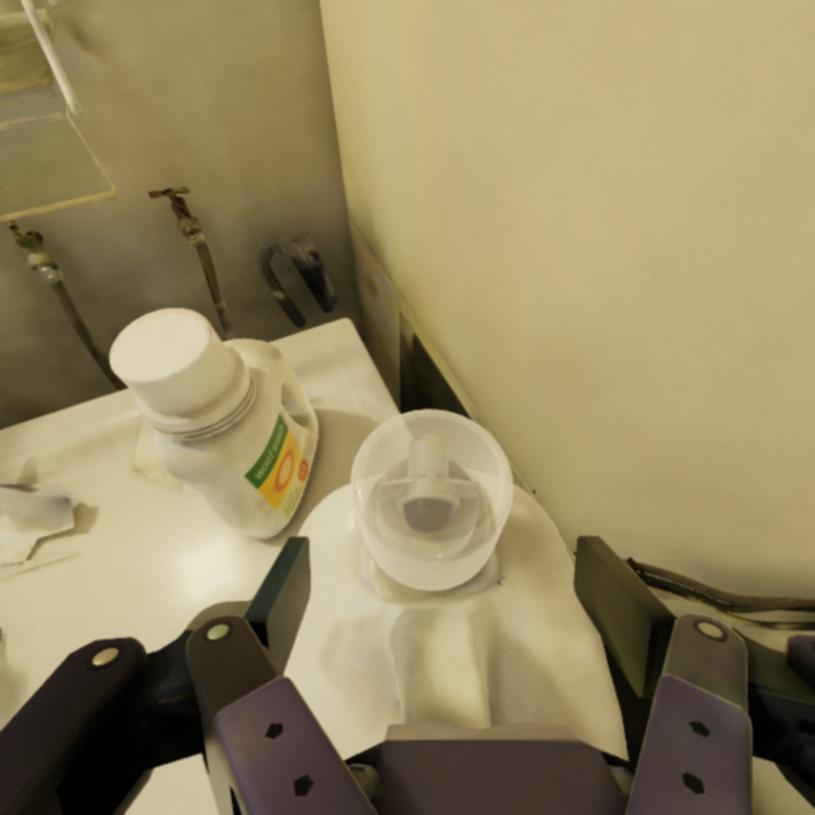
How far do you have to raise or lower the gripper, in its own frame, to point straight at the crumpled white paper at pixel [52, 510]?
4.1 inches down.

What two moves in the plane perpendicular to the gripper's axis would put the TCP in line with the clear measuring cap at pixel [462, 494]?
0.3 inches right, 0.6 inches up.

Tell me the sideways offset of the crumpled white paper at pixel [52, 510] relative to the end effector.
14.4 inches left.

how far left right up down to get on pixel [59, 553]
13.9 inches left, 5.6 inches down.

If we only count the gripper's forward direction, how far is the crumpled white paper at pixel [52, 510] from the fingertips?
Approx. 9.4 inches.

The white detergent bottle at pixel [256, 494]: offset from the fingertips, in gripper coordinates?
5.3 inches left, 2.3 inches down, 6.8 inches forward.

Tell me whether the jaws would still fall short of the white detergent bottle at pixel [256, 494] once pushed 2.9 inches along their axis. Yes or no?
Yes.

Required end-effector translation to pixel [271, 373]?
4.6 inches left, 1.6 inches up, 7.0 inches forward.

